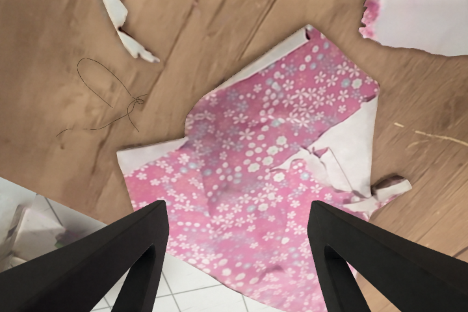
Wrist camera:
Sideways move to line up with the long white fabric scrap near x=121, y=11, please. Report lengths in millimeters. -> 89 mm left.
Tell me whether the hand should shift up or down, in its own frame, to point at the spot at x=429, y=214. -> Shift down.
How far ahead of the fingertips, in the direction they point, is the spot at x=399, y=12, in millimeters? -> Approximately 143 mm.
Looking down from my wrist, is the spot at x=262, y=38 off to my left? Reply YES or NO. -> NO
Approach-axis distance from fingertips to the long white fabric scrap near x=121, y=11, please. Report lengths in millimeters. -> 144 mm or so.
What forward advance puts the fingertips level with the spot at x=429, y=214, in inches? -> 5.1 in ahead.
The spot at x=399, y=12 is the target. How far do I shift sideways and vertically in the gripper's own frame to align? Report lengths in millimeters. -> You'd move 129 mm right and 81 mm up.
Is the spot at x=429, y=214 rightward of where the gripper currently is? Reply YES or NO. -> YES
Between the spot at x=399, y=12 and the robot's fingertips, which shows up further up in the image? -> In the image, the spot at x=399, y=12 appears further up.
